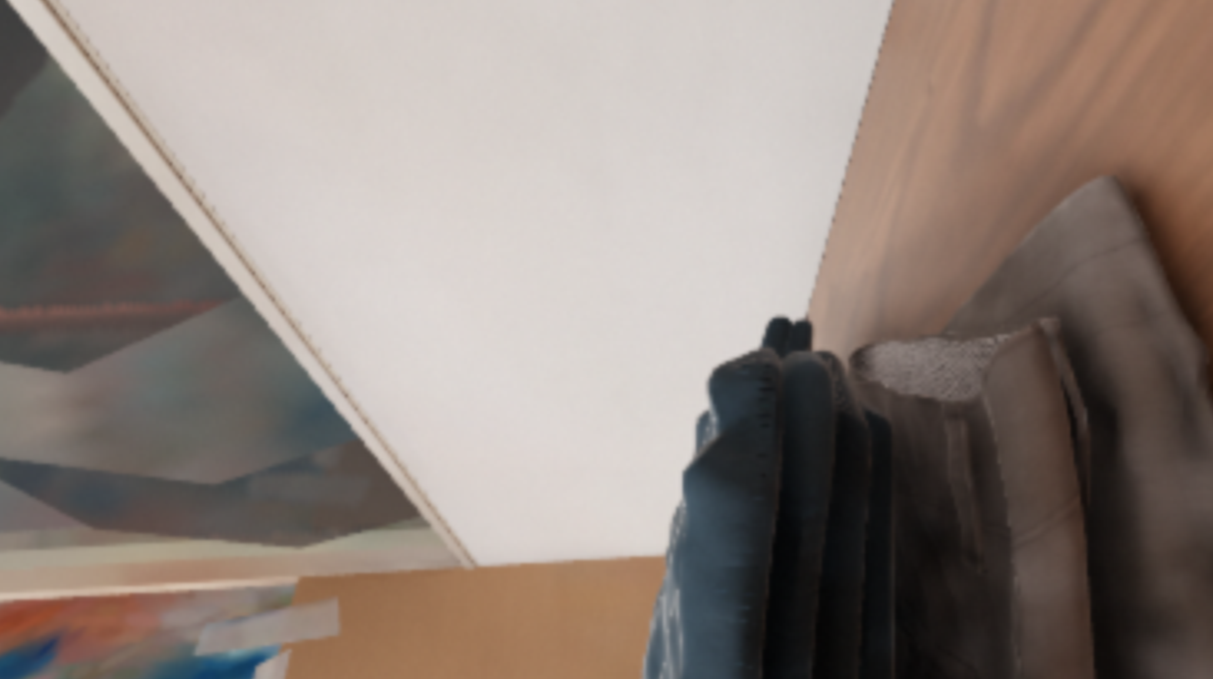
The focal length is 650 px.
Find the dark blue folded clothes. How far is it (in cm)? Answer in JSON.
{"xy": [747, 564], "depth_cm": 12.5}
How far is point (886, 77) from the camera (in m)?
0.311
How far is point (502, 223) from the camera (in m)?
0.394
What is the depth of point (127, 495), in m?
0.728
